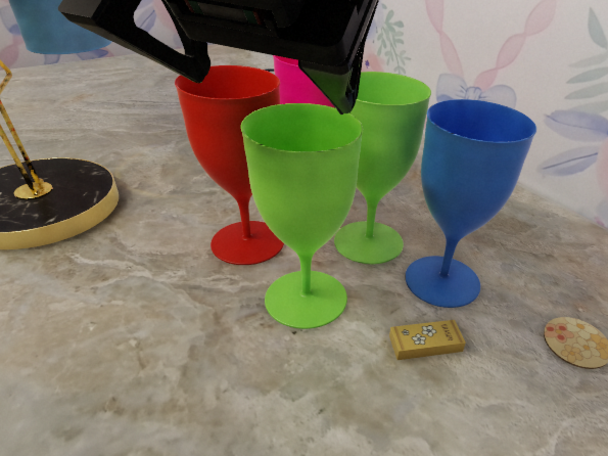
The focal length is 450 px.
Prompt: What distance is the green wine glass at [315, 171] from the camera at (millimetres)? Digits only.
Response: 292

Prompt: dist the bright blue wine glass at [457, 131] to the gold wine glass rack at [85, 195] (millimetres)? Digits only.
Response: 394

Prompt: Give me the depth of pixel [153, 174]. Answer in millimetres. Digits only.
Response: 606

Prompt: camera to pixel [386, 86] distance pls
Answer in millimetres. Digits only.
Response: 423

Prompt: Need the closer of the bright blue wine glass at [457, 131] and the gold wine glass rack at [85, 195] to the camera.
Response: bright blue wine glass

